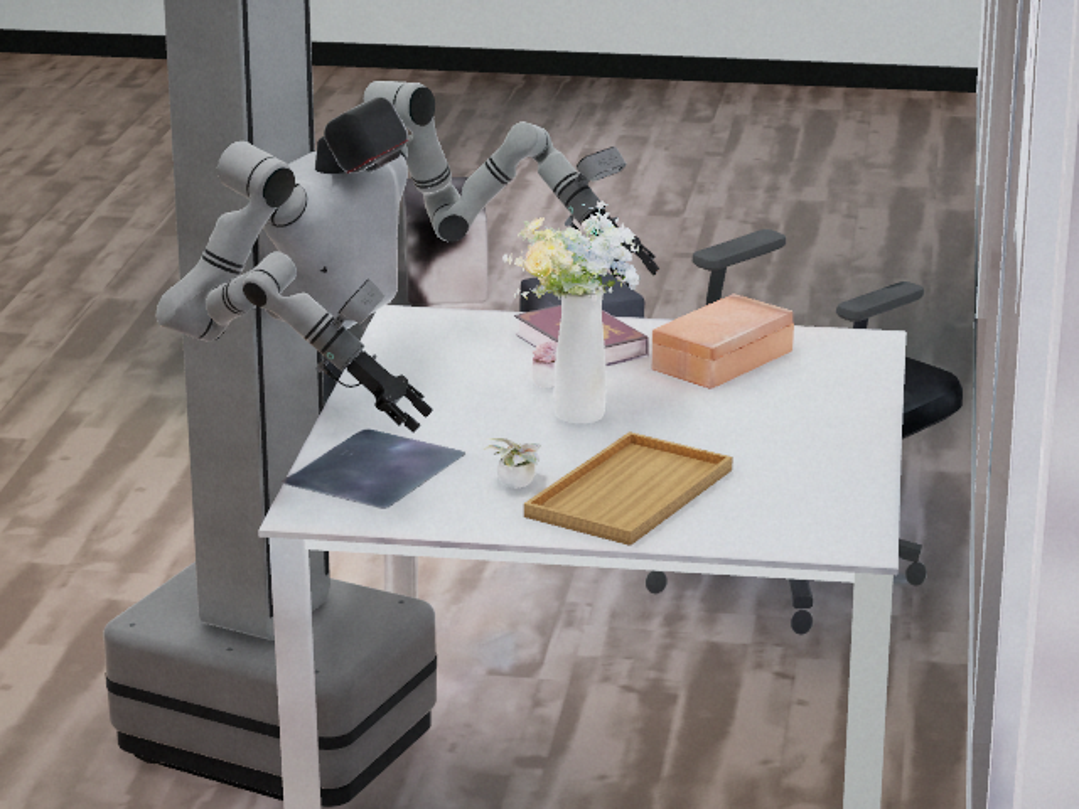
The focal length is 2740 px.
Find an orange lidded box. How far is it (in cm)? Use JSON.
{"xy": [737, 324], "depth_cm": 499.4}
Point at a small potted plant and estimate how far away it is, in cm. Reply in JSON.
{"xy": [520, 460], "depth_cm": 448.8}
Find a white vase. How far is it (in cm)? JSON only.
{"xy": [574, 398], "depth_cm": 475.4}
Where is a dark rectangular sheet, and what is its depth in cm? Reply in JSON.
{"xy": [383, 469], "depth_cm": 459.5}
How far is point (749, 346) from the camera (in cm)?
497.1
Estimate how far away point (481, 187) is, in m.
4.98
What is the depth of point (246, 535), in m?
4.95
